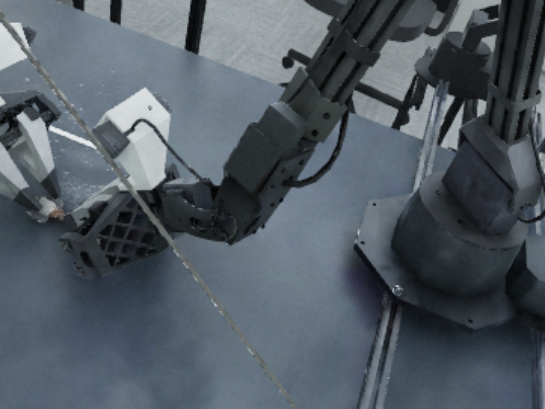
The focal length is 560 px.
Please tell me the depth of the point at column 169, row 198 as seen from the camera.
Options: 0.051 m | 0.233 m | 0.109 m | 0.500 m
Answer:
0.500 m
Distance of the point at column 110, row 216 relative to the point at column 301, row 234?
Options: 0.120 m | 0.055 m | 0.026 m | 0.260 m
Answer:
0.260 m
Compute the depth of the point at column 301, row 234 in camera coordinates.
Options: 1.389 m | 0.173 m | 0.347 m | 0.694 m
Answer:
0.694 m
Between the point at column 110, row 216 and the point at column 458, row 358, which is at greater depth?
Options: the point at column 110, row 216 | the point at column 458, row 358
Answer:
the point at column 458, row 358
Give the depth of the point at column 267, row 196 relative to the camera.
Options: 0.984 m | 0.451 m
Answer:
0.451 m
